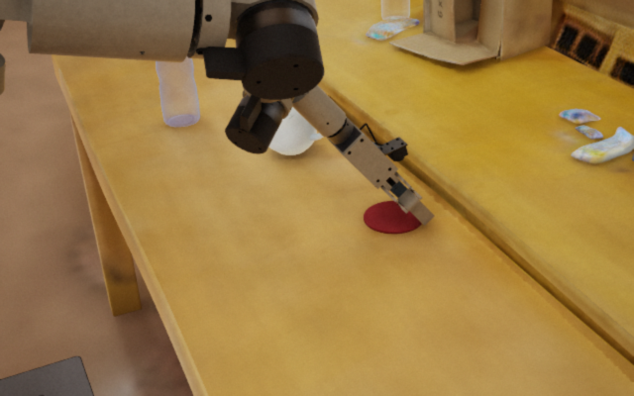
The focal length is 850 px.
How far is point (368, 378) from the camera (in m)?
0.947
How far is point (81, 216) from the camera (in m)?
2.805
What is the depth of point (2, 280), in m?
2.495
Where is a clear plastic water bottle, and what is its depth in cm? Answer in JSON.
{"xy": [172, 82], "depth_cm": 152.9}
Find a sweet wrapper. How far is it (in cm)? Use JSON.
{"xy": [582, 116], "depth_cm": 136.9}
